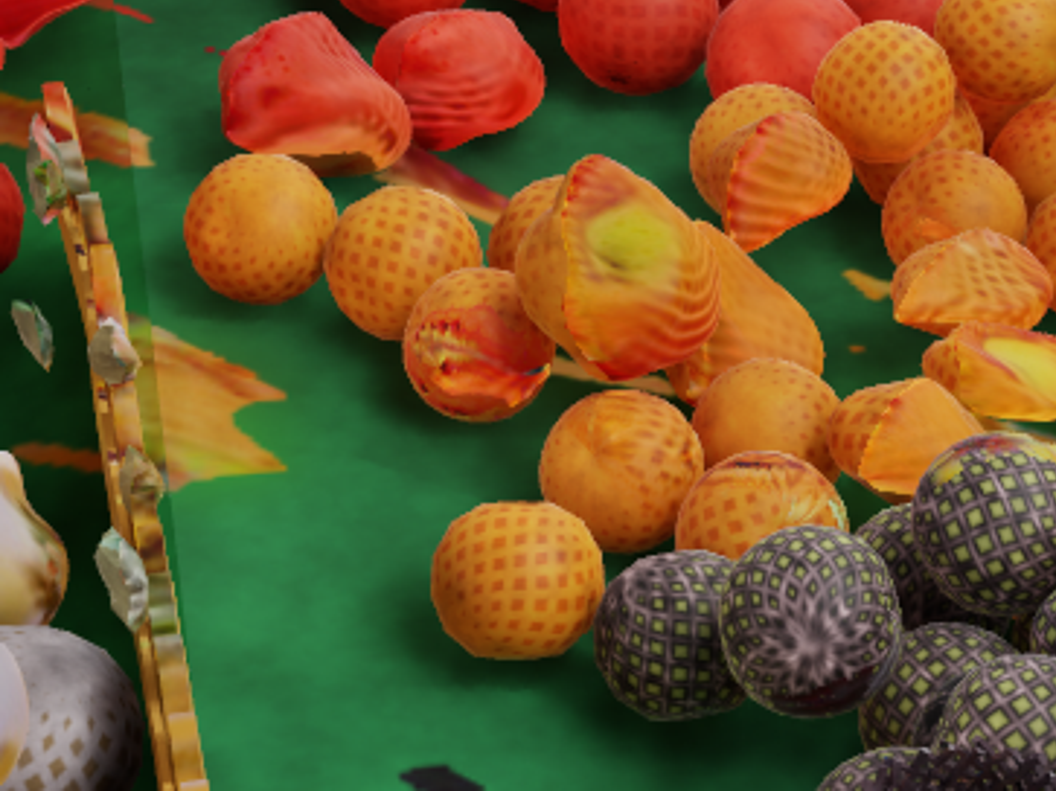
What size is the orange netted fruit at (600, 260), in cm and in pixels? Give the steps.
Actual span ≈ 8.8 cm
Opposite edges: (549, 209), (694, 354)
Span in pixels = √((694 - 549)² + (354 - 209)²) = 205 px
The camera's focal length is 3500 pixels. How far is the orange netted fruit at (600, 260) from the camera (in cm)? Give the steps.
Depth = focal length × actual span / span in pixels = 3500 × 8.8 / 205 = 150.2 cm
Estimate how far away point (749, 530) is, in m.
1.42
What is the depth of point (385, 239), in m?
1.56
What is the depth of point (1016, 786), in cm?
117.8
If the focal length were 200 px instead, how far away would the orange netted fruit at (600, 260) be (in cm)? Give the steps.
Depth = focal length × actual span / span in pixels = 200 × 8.8 / 205 = 8.6 cm
